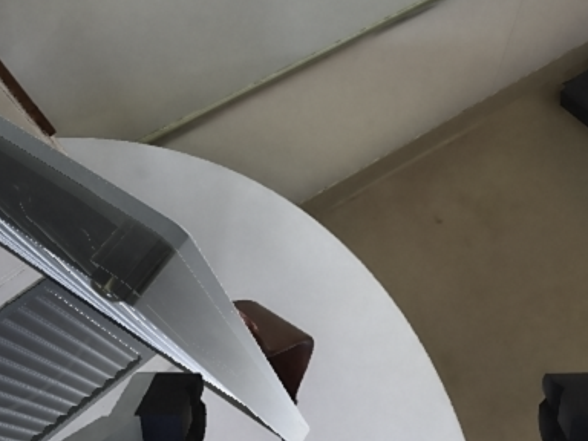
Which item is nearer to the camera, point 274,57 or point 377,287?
point 377,287

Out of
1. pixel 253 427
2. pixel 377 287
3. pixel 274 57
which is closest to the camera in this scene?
pixel 253 427

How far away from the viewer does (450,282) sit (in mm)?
1339

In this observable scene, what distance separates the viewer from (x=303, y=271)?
0.610 meters

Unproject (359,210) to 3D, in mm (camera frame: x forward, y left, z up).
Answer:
(1444, -165, 25)

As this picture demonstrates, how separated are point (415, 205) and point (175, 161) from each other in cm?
87.2

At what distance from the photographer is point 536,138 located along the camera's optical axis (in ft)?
4.889

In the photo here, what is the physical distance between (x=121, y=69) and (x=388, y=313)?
1.526 feet

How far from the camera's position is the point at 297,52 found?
912 mm

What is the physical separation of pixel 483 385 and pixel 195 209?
0.859 meters

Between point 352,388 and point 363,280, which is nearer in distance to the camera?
point 352,388

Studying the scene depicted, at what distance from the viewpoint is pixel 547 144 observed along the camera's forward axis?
1479 millimetres

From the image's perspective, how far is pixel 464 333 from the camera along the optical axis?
4.212ft

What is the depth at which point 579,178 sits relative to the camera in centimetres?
142.7

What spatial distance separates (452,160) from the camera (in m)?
1.484

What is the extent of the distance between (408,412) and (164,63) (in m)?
0.544

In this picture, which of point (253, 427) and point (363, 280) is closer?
point (253, 427)

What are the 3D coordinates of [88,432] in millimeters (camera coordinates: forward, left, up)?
(115, 39, -40)

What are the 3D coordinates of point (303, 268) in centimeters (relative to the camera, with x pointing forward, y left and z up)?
(61.1, -1.1, -5.1)

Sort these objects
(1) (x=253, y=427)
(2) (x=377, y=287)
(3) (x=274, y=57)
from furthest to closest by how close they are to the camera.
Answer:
(3) (x=274, y=57) > (2) (x=377, y=287) > (1) (x=253, y=427)

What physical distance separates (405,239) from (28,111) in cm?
112.3

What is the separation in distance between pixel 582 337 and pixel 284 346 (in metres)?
1.316

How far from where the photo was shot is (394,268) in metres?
1.367
